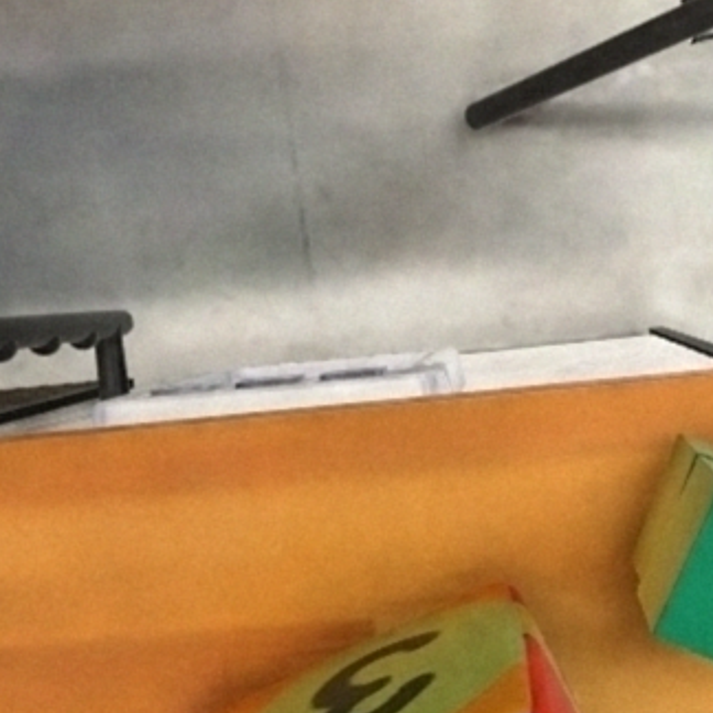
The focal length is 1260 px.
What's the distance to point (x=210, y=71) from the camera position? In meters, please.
0.853m
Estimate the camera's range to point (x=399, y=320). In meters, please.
0.847m
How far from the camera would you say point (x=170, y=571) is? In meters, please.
0.280m
